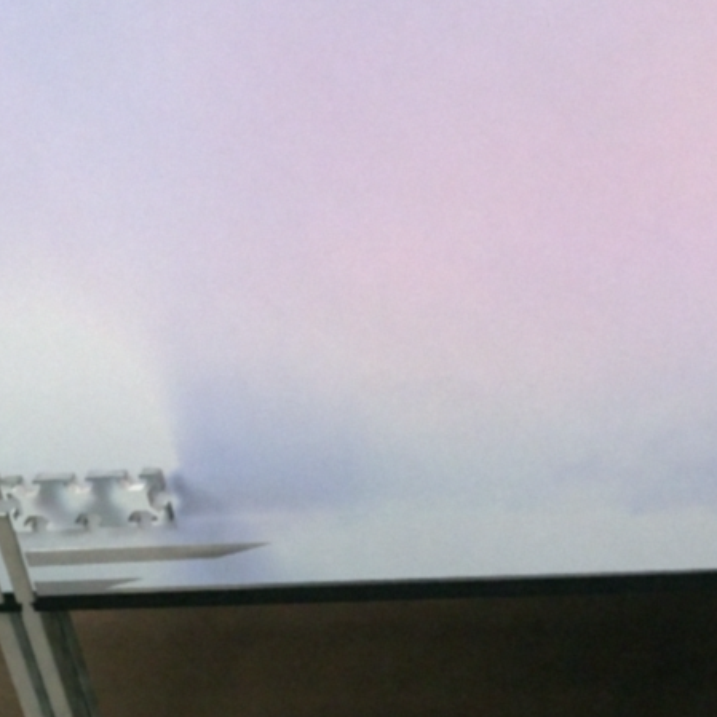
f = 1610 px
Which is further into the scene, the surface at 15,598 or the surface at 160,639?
surface at 160,639
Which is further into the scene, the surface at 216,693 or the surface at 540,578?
surface at 216,693
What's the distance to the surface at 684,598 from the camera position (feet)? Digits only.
6.4
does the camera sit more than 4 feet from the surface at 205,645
yep
